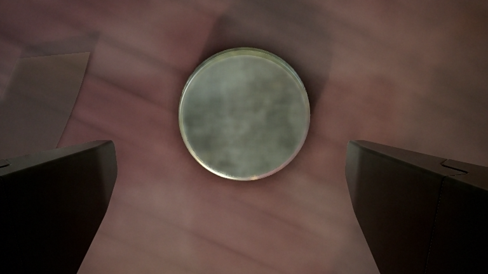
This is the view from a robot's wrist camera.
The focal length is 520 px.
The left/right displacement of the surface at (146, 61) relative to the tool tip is 3 cm left.
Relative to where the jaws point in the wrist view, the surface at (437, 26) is 2 cm up.
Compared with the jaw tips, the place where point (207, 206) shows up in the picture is lower.
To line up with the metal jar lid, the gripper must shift right.
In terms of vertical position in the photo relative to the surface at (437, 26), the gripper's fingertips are further down.
